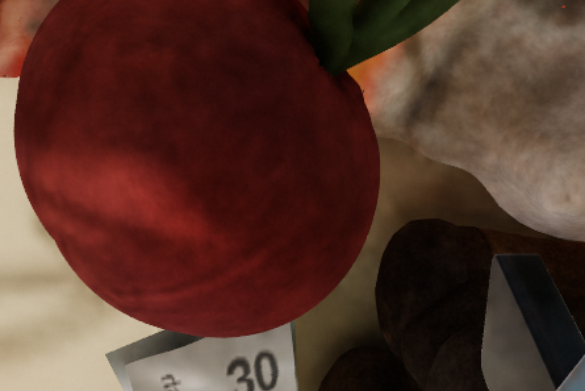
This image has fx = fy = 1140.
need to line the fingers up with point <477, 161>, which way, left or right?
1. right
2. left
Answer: 1.
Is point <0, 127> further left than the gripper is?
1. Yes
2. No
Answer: 1.
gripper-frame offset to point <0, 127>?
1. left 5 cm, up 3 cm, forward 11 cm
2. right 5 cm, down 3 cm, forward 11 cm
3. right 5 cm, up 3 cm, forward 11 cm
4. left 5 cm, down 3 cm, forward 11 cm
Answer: 4.
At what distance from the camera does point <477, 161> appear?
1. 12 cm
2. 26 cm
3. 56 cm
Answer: 2.
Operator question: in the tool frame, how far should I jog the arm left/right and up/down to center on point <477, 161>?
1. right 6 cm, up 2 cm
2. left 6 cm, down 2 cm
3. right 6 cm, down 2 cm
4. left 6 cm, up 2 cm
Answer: 3.
